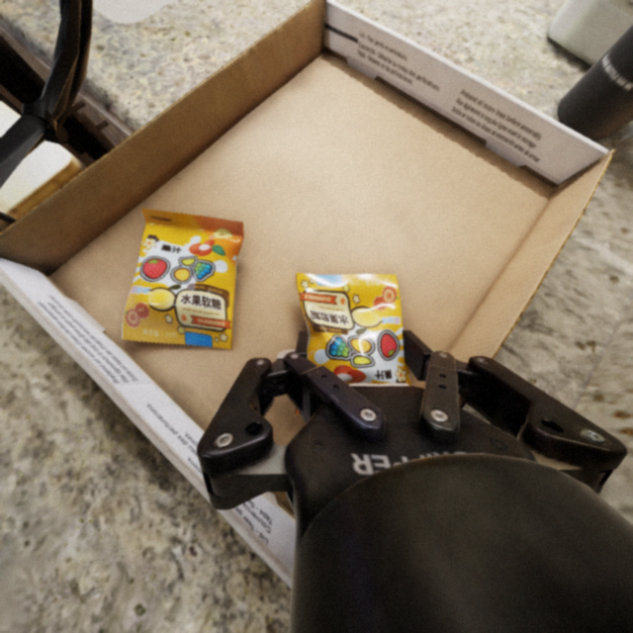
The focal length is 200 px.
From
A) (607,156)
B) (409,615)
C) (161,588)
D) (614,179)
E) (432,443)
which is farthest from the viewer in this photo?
(614,179)

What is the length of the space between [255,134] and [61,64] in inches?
7.53

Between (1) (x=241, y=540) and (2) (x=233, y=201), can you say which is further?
(2) (x=233, y=201)

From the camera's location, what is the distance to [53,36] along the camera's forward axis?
10.05 inches

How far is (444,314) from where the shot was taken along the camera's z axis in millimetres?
182

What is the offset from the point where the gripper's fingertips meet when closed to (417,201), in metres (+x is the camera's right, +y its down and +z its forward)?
(0.073, -0.135, 0.034)

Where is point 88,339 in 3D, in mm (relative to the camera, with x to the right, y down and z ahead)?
(-167, 17, 149)

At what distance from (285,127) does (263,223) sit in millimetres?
123

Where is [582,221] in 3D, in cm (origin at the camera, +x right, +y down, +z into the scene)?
(27.2, -9.8, 20.9)

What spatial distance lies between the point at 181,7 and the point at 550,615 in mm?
547

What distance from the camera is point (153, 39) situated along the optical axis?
0.257 m

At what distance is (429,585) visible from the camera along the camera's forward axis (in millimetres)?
26

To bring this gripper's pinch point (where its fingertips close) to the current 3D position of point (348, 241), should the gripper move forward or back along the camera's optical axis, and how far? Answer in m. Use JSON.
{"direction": "forward", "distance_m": 0.023}

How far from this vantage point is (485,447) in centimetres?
6.8

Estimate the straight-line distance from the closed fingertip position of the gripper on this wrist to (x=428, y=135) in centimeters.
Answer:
24.5

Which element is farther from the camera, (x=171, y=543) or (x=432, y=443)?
(x=171, y=543)

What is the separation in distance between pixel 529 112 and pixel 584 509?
1.010 ft

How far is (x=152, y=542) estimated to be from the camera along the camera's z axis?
0.146m

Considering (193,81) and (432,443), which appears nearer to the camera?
(432,443)

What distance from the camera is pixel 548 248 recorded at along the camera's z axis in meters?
0.162

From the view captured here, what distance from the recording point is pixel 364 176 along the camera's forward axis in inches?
8.39

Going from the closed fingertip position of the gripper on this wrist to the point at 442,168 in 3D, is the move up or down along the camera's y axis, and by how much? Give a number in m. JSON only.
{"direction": "up", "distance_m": 0.175}

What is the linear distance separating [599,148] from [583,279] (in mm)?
112

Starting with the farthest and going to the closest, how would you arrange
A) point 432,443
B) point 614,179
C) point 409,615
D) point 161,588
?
point 614,179 → point 161,588 → point 432,443 → point 409,615

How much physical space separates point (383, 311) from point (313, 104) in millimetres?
255

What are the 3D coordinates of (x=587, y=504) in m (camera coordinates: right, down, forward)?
(0.044, 0.030, 0.033)

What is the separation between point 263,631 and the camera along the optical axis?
0.447 feet
